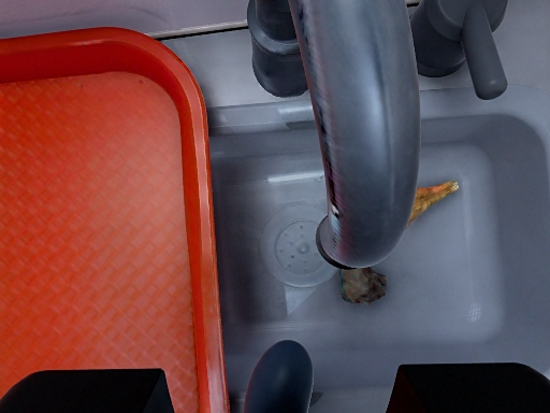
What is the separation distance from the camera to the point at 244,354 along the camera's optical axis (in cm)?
23.8

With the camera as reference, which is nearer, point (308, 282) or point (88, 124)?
point (88, 124)

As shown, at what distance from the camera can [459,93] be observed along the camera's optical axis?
191 mm

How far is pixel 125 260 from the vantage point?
19.3 cm

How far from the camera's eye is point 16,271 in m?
0.196

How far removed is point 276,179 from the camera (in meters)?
0.258

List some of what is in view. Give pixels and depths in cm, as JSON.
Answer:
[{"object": "grey brown rock", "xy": [365, 282], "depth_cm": 22.4}]

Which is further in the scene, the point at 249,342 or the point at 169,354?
the point at 249,342

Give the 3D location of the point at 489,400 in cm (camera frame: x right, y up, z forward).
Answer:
(2.6, -2.4, 4.1)

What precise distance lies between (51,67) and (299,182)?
0.562 ft

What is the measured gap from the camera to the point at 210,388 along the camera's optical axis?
17.3 centimetres

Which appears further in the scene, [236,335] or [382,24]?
[236,335]

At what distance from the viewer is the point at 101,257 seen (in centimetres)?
19.4

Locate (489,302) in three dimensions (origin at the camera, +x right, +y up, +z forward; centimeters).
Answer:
(15.2, -6.8, 24.1)

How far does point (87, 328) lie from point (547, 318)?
0.869 ft

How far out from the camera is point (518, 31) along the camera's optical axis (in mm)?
195

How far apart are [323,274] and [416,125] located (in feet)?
0.656

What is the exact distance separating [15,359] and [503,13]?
0.309m
